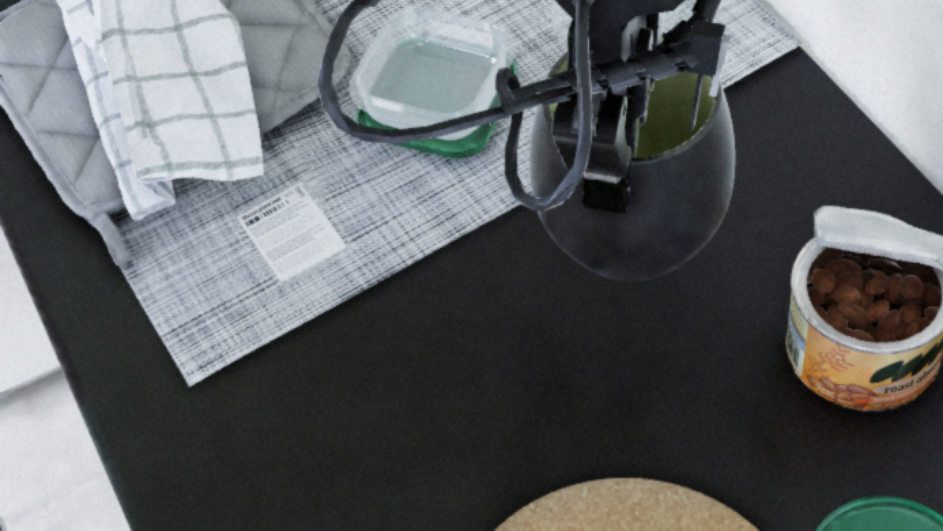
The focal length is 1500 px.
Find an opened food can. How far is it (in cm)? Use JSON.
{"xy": [834, 366], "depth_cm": 78.9}
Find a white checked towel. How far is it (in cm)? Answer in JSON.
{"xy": [159, 124], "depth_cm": 91.5}
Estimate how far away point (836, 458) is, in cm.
79.9
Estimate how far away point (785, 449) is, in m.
0.804
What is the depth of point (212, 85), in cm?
95.1
